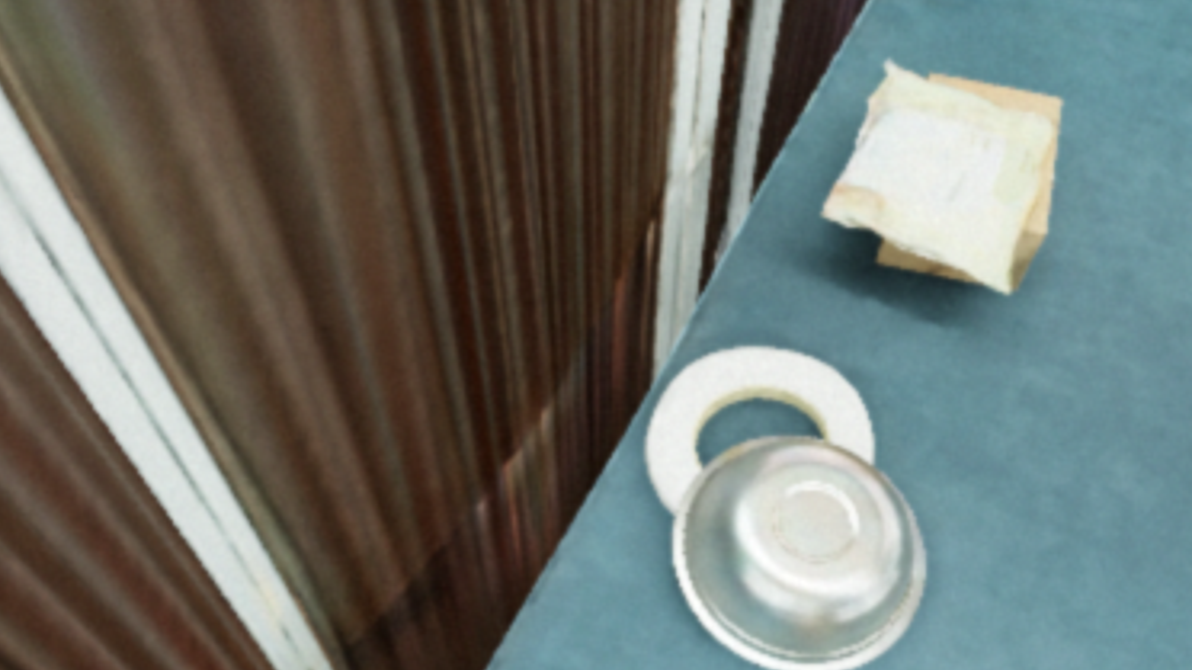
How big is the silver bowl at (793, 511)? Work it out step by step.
Real size ≈ 13.1 cm
Edges: (708, 464), (890, 647)
Size in the image = √((890 − 708)² + (647 − 464)²) = 258 px
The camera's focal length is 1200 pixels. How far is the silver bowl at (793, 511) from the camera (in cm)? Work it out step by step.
Distance from the camera = focal length × real size ÷ size in the image = 1200 × 13.1 ÷ 258 = 60.9 cm
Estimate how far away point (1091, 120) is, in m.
0.799
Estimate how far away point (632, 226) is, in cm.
84.8
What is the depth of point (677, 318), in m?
1.078
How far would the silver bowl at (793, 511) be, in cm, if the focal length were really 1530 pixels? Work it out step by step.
Distance from the camera = focal length × real size ÷ size in the image = 1530 × 13.1 ÷ 258 = 77.7 cm
